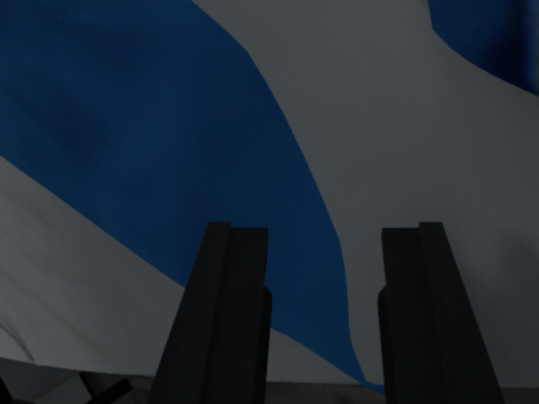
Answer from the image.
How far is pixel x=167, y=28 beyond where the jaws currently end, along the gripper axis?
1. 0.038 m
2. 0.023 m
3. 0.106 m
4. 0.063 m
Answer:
3.
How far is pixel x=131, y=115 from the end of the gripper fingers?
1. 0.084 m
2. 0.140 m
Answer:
2.
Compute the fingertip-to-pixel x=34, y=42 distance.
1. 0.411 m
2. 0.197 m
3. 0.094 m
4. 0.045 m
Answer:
2.
